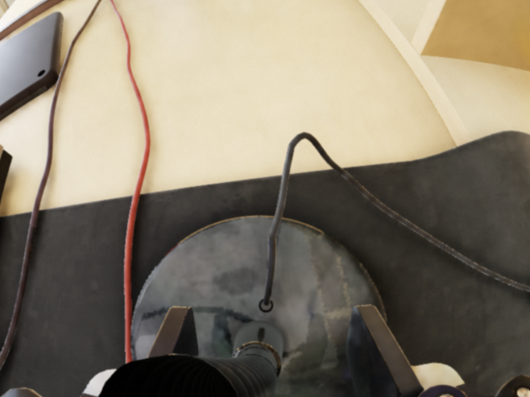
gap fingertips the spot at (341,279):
0.050 meters
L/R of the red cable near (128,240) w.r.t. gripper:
Left
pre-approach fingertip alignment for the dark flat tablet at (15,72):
Left: 0.266 meters, up: 0.146 meters
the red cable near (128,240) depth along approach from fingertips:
0.066 meters
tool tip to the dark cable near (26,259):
0.165 meters
